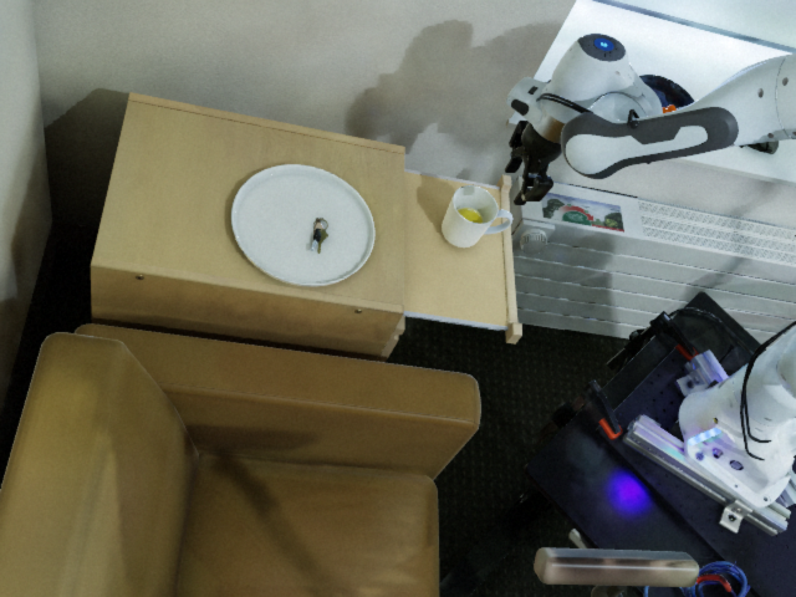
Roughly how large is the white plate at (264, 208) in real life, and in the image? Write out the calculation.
Actual size ~ 26.5 cm
Edges: (231, 225), (374, 225)
Size in the image = 374 - 231 = 143 px
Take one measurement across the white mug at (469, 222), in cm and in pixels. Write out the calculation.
Actual size ~ 12.2 cm
Edges: (450, 243), (493, 197)
Size in the image = sqrt((493 - 450)**2 + (243 - 197)**2) = 63 px
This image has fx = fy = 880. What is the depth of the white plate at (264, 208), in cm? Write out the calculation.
Distance = focal length * actual size / size in the image = 880 * 26.5 / 143 = 163.1 cm
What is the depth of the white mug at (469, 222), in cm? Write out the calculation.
Distance = focal length * actual size / size in the image = 880 * 12.2 / 63 = 170.4 cm
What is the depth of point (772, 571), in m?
1.50
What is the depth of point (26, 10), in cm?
157.5
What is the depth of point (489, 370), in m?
2.43
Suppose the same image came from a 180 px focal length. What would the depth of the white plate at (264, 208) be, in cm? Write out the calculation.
Distance = focal length * actual size / size in the image = 180 * 26.5 / 143 = 33.4 cm
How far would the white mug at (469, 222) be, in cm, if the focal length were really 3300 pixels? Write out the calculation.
Distance = focal length * actual size / size in the image = 3300 * 12.2 / 63 = 639.0 cm
